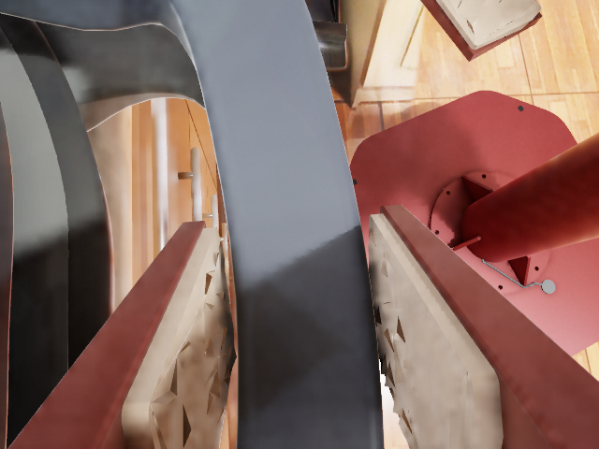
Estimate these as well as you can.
**What's the length of the vector from the spot at (352, 76) to the spot at (565, 119), in metres?**
Roughly 0.609m.

**Is the spot at (384, 161) further back in the scene than the spot at (266, 300)?**
Yep.

**Along the viewing direction, how far away is the spot at (565, 119), in metres?**
Roughly 1.229m.

**Checking: how far is the spot at (518, 131) from my camera right now, in metres?**
Roughly 0.946m.

**Guess how far the spot at (520, 274) is from the lens. (Unit: metres)**
Roughly 0.848m.

**Given 0.5m, is the spot at (352, 76) nearer the camera than that?**
Nope.

**Calculate the distance from the spot at (520, 274) to the spot at (266, 300). (Unit: metres)**
Roughly 0.900m.

**What's the z-distance of the spot at (573, 289) from the camera, in metres?**
Roughly 0.879m.

